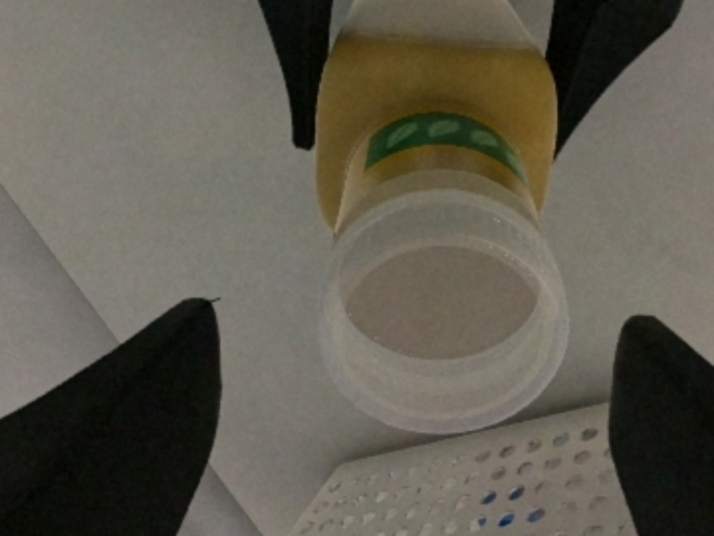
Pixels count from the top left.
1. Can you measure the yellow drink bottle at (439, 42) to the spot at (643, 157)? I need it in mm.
156 mm
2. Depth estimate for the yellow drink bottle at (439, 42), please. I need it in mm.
163 mm
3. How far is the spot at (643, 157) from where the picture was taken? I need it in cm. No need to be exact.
28 cm
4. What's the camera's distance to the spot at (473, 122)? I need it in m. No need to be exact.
0.15 m
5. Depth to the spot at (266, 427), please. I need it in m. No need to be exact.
0.49 m
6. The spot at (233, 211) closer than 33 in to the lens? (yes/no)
yes
